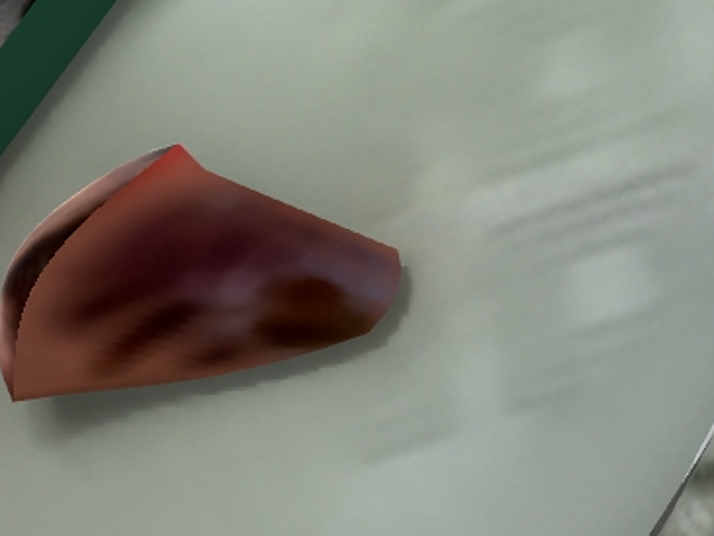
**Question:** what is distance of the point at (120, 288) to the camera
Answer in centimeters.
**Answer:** 41.1 centimetres

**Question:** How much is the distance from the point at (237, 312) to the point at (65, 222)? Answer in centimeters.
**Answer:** 2.1 centimetres

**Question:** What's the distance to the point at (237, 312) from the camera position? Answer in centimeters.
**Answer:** 40.7 centimetres

